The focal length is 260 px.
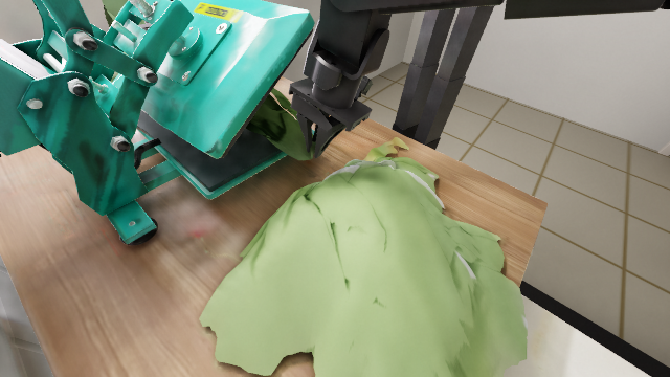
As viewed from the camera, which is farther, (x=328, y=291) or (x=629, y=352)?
(x=629, y=352)

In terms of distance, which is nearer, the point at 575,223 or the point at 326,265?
the point at 326,265

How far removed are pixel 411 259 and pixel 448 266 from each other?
5.0cm

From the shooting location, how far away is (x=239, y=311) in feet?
0.953

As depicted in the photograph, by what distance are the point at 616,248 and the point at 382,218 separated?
1.720 meters

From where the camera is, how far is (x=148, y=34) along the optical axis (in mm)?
306

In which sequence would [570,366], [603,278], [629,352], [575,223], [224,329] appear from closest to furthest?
[224,329] < [570,366] < [629,352] < [603,278] < [575,223]

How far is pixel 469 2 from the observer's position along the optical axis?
0.197 m

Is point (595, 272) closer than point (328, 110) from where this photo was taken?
No

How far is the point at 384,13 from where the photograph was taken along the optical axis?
0.237 meters

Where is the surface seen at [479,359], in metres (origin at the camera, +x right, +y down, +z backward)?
(0.153, 0.181, -0.277)

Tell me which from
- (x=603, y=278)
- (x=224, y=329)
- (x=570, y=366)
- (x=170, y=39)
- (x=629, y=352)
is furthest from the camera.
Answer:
(x=603, y=278)

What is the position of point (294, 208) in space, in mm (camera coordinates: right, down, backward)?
(-55, 28, -355)

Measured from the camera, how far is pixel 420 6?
0.217 metres

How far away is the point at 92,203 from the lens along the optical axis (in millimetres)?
349

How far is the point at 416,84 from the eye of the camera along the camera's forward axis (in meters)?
0.772

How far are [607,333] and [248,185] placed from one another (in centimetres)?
148.4

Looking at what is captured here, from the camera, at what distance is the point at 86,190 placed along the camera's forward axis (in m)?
0.335

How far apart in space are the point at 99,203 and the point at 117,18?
250 millimetres

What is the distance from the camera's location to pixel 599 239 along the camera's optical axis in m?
1.359

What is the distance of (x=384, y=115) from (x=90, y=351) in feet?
6.651

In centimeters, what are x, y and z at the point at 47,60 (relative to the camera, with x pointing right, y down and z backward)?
(-33.8, -15.1, -30.8)

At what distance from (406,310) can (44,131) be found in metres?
0.421
